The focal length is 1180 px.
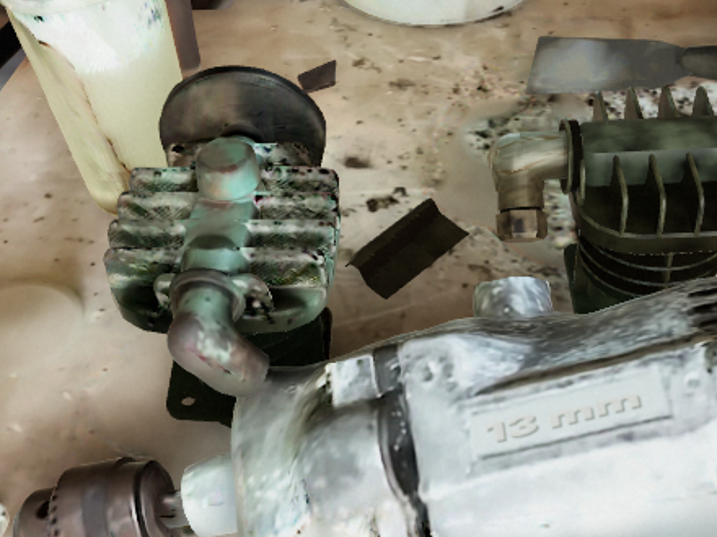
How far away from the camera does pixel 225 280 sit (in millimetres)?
510

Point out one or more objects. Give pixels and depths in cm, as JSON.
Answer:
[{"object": "pale yellow plastic cup", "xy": [119, 25], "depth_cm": 64.7}, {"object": "scraper", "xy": [672, 64], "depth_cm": 82.6}, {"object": "grey electric drill", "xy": [494, 432], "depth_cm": 44.5}, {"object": "dark flat offcut", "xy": [323, 80], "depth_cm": 83.7}]

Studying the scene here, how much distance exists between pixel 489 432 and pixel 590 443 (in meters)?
0.038

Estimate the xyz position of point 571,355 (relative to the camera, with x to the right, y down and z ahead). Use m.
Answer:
(0.082, 0.034, 0.456)

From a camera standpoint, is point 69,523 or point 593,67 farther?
point 593,67

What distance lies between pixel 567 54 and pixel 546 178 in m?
0.287

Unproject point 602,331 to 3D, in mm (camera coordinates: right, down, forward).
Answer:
(95, 24, 462)

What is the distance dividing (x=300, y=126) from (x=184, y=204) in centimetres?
7.4

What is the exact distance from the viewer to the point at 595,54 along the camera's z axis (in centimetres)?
84.3

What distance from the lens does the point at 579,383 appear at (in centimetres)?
44.4

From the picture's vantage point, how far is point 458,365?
46.3cm

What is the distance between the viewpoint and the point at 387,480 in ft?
1.467

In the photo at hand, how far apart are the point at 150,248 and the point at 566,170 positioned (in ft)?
0.674

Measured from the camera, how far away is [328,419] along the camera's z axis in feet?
1.534

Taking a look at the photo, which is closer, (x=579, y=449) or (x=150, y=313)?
(x=579, y=449)

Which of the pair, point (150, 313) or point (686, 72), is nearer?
point (150, 313)

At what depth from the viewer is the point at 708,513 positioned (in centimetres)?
42.7

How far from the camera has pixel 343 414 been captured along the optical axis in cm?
46.6
